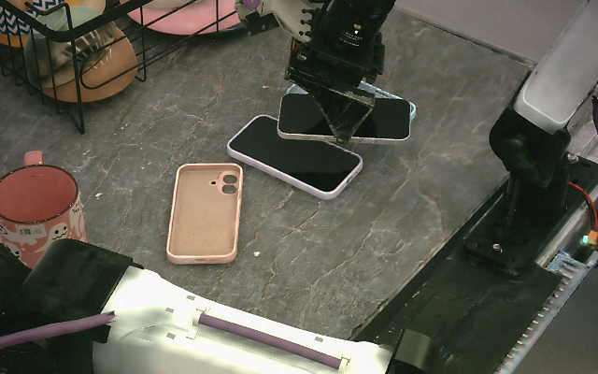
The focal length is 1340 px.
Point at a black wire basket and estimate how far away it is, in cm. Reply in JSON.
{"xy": [101, 20], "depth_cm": 150.3}
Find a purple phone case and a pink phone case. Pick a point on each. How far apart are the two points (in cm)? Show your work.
Purple phone case: at (306, 188), depth ≈ 150.5 cm
Pink phone case: at (200, 220), depth ≈ 147.3 cm
Gap across the image ≈ 12.2 cm
Depth gap = 150.5 - 147.3 = 3.2 cm
Straight-line distance = √(gap across the image² + depth gap²) = √(12.2² + 3.2²) = 12.6 cm
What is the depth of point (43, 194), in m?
1.40
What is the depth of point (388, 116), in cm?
148.9
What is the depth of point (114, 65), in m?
1.59
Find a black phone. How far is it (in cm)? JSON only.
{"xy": [263, 136], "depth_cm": 156.5}
